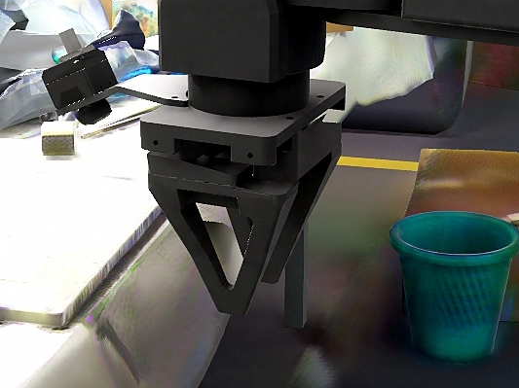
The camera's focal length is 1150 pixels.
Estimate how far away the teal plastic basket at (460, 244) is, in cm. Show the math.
Actual size: about 32.1 cm
Edge pixels: (456, 211), (456, 363)
Size in pixels = 363 - 211 = 152 px
Depth = focal length * actual size / size in pixels = 1150 * 32.1 / 152 = 242.9 cm
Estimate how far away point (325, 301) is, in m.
2.562
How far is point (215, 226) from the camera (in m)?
0.951
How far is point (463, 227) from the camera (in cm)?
240.3
